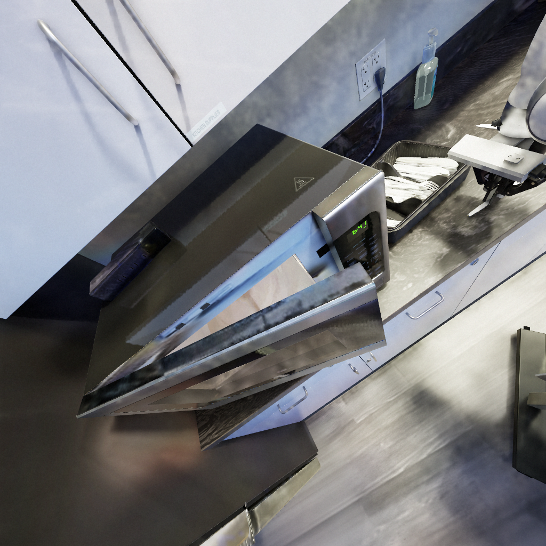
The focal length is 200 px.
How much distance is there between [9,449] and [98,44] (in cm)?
58.5

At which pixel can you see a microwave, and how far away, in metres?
[139, 371], 0.303 metres

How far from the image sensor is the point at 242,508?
1.787 ft

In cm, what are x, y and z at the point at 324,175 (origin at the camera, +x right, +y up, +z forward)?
(8.2, 15.4, 31.3)

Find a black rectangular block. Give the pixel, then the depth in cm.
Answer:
[140, 249], 43.6 cm

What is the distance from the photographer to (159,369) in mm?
285

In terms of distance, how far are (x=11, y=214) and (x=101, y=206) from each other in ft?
0.365

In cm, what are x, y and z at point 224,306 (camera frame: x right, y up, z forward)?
(-8.6, -5.9, 34.7)

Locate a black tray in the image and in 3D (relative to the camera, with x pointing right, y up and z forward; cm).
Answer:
(423,207), at (37.4, 16.3, 49.2)

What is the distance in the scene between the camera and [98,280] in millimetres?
443

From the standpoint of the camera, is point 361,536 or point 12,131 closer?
point 12,131

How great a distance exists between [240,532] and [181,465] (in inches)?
9.06

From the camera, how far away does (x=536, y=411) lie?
0.789m

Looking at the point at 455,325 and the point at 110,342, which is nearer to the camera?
the point at 110,342

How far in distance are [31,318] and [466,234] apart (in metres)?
1.025

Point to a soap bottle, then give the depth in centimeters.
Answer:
(425,91), 72.1 centimeters

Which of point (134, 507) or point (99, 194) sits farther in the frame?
point (134, 507)

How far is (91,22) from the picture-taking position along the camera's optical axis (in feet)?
0.746

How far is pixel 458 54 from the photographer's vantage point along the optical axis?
0.752 m

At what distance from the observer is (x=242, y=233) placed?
344 mm

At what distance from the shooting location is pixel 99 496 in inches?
13.65
